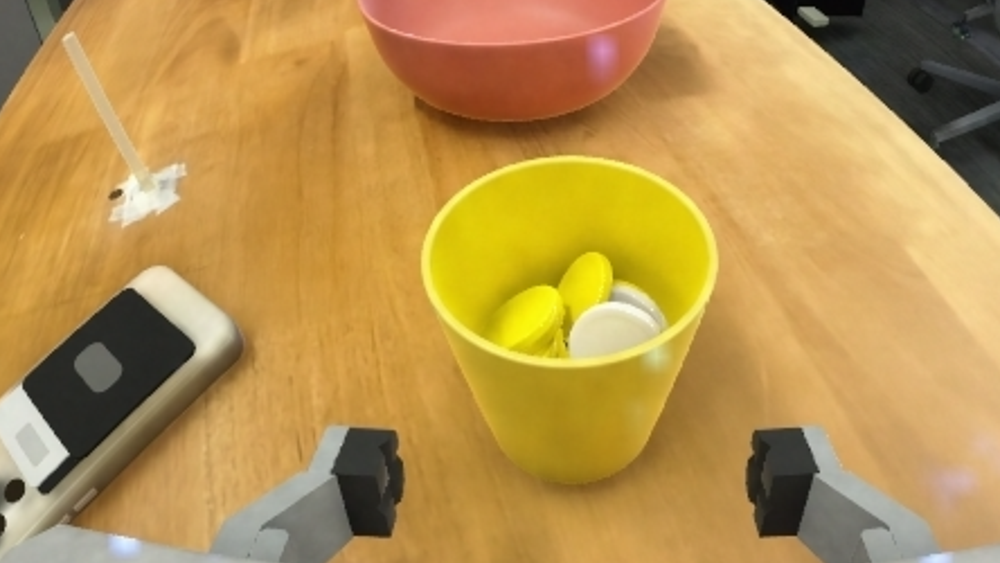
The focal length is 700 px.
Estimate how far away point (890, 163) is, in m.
0.34
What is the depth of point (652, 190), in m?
0.20
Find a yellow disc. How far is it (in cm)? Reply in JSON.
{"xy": [516, 325], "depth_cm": 20.9}
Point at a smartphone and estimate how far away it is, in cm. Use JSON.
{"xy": [55, 453], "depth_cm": 20.3}
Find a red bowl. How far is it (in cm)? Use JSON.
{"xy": [523, 5], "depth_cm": 44.0}
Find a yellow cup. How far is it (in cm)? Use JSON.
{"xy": [631, 210], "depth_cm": 21.2}
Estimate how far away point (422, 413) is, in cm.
24.1
